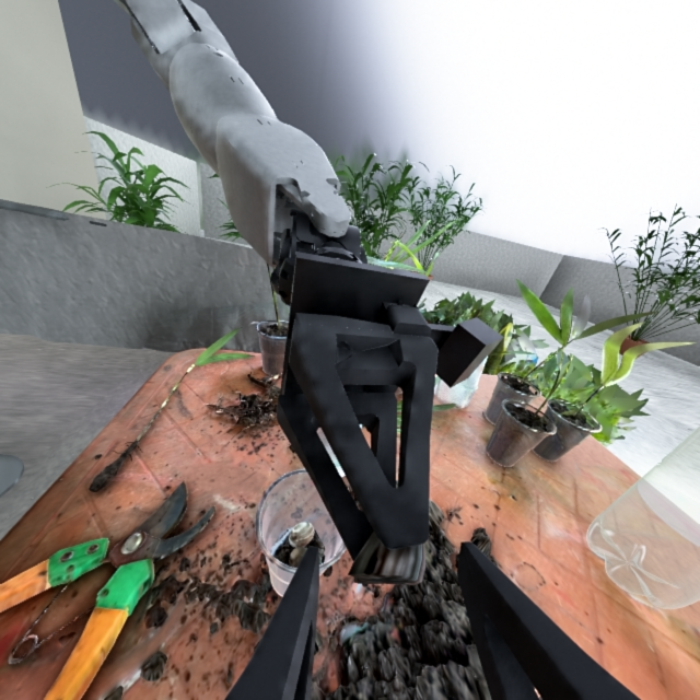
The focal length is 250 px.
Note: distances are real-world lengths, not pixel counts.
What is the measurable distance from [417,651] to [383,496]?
8.75 inches

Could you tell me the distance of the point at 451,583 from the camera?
0.237 metres

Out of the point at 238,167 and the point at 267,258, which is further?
the point at 267,258

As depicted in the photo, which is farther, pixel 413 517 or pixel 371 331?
pixel 371 331

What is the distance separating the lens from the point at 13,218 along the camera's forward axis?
493 millimetres

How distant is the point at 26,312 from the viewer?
1.841 ft

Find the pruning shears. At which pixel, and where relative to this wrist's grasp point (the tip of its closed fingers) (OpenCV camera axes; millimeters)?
[141,558], offset (-182, 104, 125)

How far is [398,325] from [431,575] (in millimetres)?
258

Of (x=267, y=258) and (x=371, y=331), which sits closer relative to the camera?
(x=371, y=331)

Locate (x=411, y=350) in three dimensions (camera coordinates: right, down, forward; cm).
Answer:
(2.7, 0.0, 11.0)

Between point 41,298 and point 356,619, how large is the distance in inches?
32.84

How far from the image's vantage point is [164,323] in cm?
61.4

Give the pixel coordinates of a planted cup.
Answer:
(568,434)

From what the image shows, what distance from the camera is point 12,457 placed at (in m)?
0.904

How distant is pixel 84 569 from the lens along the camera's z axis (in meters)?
0.194

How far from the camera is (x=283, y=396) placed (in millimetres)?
129

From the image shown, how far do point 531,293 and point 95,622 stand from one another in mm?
578

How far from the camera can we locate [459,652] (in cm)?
18.7

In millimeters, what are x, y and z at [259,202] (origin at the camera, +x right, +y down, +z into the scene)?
(-79, -129, 219)
